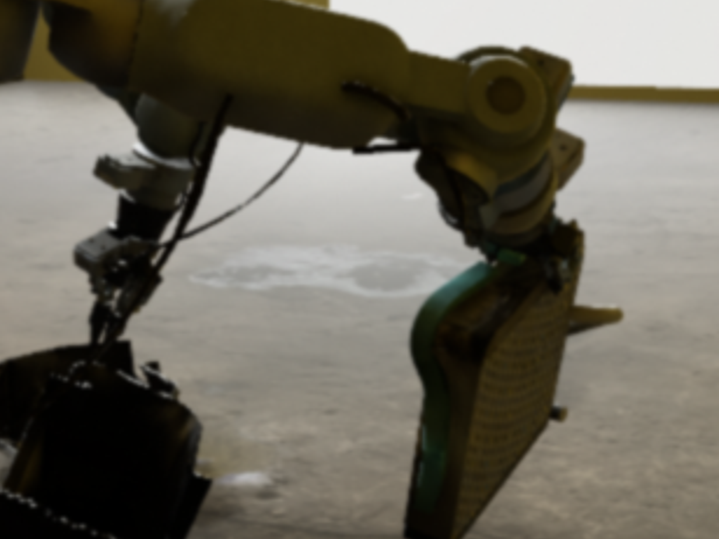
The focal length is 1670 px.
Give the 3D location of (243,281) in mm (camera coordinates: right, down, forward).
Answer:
(-222, 22, 3204)

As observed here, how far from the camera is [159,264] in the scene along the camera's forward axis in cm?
109.5

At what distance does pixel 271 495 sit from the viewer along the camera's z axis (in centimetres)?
203.0

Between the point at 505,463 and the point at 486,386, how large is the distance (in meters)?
0.165

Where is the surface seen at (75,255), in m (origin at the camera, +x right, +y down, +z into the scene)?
(-0.322, -0.016, 1.884)

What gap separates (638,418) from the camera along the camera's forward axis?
2.312 meters

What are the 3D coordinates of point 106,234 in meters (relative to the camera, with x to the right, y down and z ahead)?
(-0.290, -0.040, 1.903)

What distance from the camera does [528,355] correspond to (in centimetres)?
141.8

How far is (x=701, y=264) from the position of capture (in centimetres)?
332.0

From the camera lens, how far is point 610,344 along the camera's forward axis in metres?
2.713

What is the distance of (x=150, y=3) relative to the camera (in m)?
1.096

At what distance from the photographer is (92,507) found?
1.817 m

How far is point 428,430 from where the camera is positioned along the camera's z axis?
1.333 m
